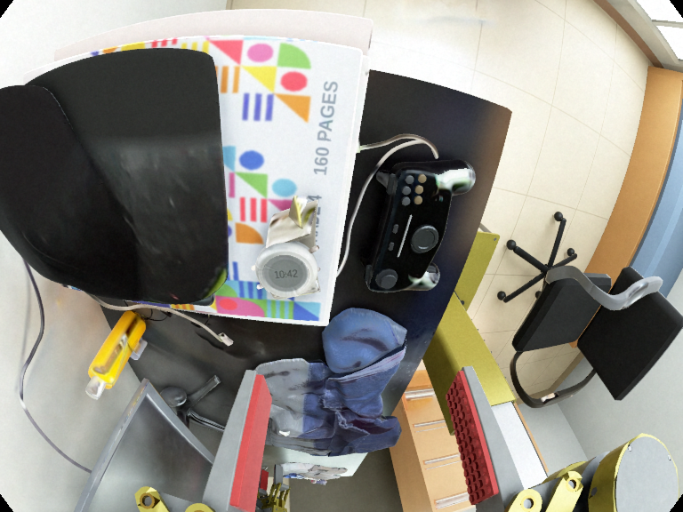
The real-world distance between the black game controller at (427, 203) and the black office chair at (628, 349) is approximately 142.1 centimetres.
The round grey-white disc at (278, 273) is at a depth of 17.8 centimetres.
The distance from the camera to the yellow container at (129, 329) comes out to 31.9 centimetres.
